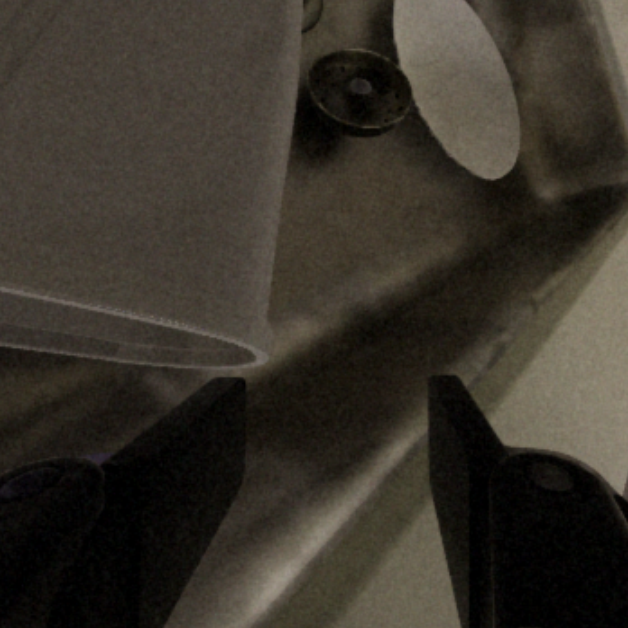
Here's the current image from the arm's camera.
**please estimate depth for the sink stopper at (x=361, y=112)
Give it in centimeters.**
27.3 cm from the camera.

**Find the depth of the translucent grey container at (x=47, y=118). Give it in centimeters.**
10.2 cm.

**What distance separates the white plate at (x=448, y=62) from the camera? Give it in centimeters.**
About 37.1 cm.

